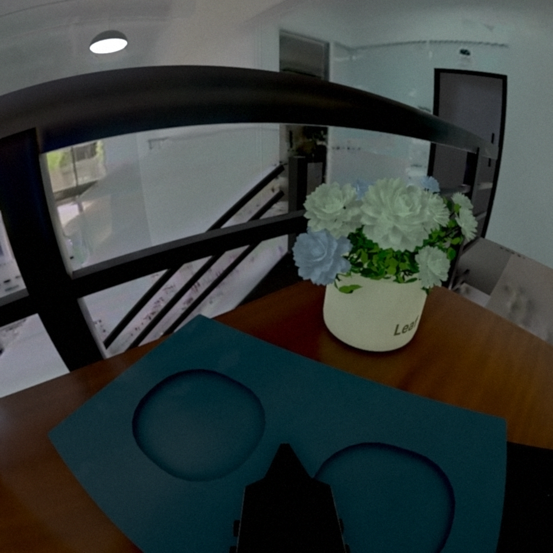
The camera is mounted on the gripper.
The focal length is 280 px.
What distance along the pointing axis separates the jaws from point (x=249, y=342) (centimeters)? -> About 8.9 cm, forward only.
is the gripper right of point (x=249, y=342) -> Yes.
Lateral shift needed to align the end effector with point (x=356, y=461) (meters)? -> Should be 0.037 m to the right.
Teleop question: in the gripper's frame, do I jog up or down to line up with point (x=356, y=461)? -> In gripper coordinates, pointing straight at point (x=356, y=461) requires the gripper to move down.
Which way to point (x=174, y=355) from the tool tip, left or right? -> From what I can see, left.
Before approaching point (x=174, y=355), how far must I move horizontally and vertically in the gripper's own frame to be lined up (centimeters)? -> Move 7.2 cm to the left and 1.2 cm up.
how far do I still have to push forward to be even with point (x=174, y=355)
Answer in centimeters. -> Close to 7.5 cm.
